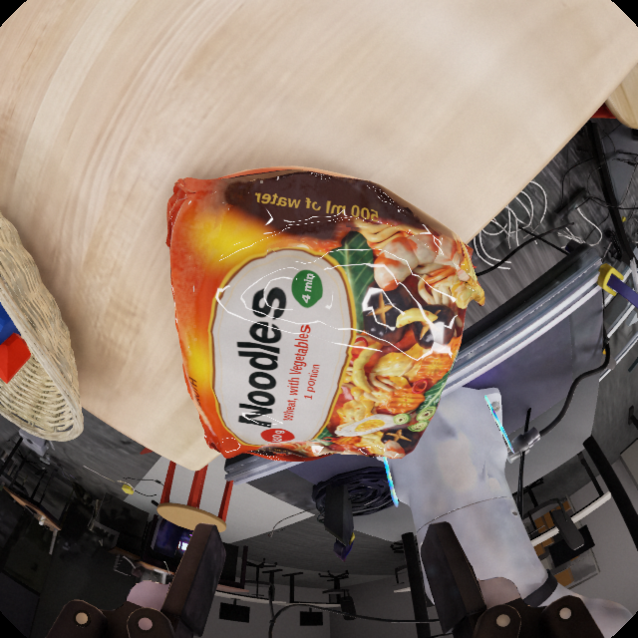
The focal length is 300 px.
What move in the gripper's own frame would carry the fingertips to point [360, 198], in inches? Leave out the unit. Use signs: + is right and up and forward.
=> 0.5, 4.4, 0.9
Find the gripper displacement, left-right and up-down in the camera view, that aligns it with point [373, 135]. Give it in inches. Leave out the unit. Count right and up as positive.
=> 0.8, 5.7
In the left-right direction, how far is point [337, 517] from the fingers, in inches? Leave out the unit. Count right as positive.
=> 1.0
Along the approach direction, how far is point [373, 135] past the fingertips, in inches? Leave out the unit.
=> 2.0
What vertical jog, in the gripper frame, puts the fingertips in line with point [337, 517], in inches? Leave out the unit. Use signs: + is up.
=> -10.2
